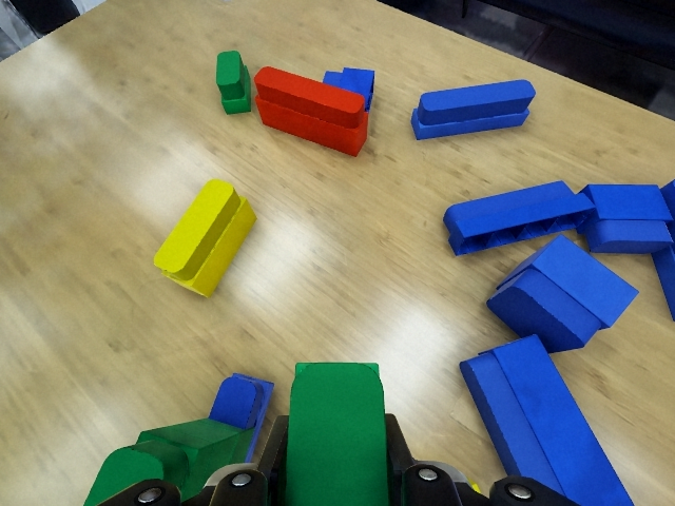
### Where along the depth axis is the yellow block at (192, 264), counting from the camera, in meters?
Close to 0.254 meters.

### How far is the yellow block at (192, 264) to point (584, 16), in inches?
24.6 inches or so.

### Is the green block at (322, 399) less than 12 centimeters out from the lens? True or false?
True.

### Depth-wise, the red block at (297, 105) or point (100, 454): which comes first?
I'd say point (100, 454).

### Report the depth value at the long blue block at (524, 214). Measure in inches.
11.1 inches or so.

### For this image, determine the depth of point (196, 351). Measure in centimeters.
Its depth is about 27.5 centimeters.

